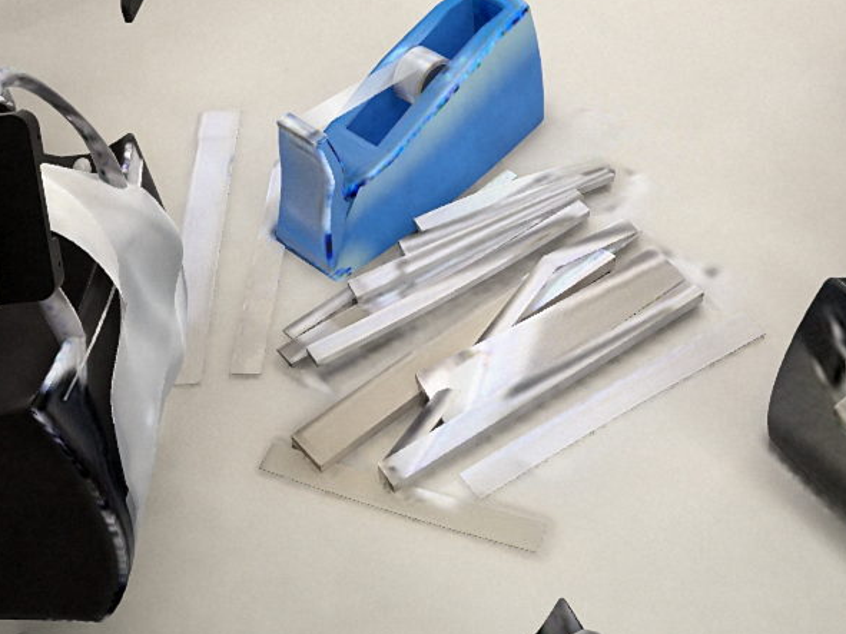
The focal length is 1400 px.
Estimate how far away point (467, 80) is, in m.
0.934
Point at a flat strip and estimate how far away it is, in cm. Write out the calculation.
Position in the image: (279, 455)
Edge pixels: (265, 457), (540, 539)
Apparent span = √((540 − 265)² + (539 − 457)²) = 287 px
Real span ≈ 17.1 cm
Distance from the camera = focal length × real span ÷ apparent span = 1400 × 17.1 ÷ 287 = 83.4 cm
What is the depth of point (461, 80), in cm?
93.0
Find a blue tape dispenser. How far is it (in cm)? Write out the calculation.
Position in the image: (374, 152)
Edge pixels: (277, 225), (536, 37)
Apparent span = √((536 − 277)² + (225 − 37)²) = 320 px
Real span ≈ 22.2 cm
Distance from the camera = focal length × real span ÷ apparent span = 1400 × 22.2 ÷ 320 = 97.1 cm
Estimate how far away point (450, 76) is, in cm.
93.0
